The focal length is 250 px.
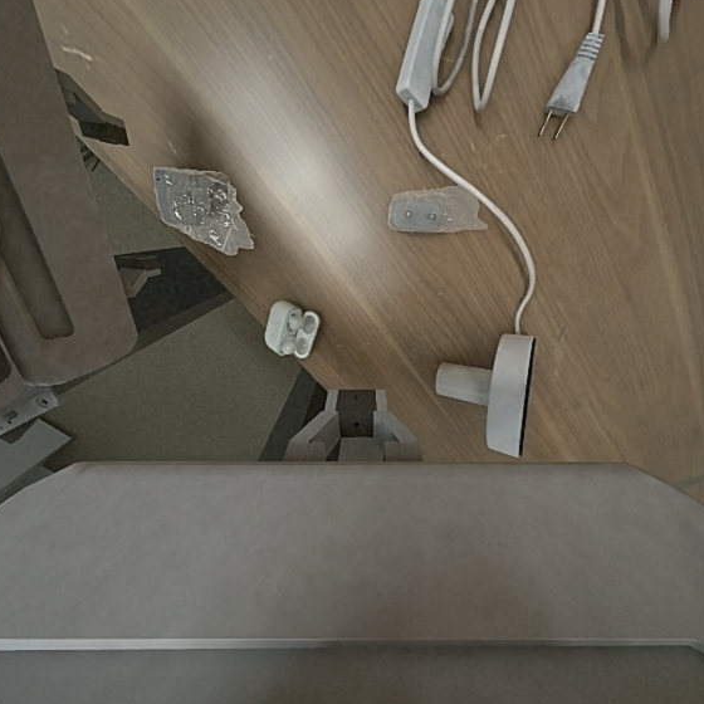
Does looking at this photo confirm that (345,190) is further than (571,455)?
No

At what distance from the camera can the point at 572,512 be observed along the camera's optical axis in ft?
0.216

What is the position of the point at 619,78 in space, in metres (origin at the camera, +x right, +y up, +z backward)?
(0.215, 0.221, -0.161)

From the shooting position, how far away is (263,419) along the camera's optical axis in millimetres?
1579

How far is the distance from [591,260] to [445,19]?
24.2cm

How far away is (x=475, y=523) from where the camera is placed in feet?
0.216

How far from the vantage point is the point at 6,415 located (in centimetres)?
34.9

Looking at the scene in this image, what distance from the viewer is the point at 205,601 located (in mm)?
59

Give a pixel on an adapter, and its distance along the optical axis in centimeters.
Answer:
[409, 208], 17.4 centimeters

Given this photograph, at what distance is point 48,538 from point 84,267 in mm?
154

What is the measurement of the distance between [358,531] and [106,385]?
6.650 ft

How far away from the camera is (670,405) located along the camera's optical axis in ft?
1.000

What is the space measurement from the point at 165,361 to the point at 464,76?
1675 mm

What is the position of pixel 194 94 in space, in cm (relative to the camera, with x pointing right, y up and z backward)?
(-12.9, 21.8, -19.6)

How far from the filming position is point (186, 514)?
7.4cm

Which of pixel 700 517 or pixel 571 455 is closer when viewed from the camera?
pixel 700 517

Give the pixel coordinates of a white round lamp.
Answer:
[493, 392]

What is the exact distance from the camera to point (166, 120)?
0.679ft

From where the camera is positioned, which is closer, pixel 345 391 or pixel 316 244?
pixel 345 391
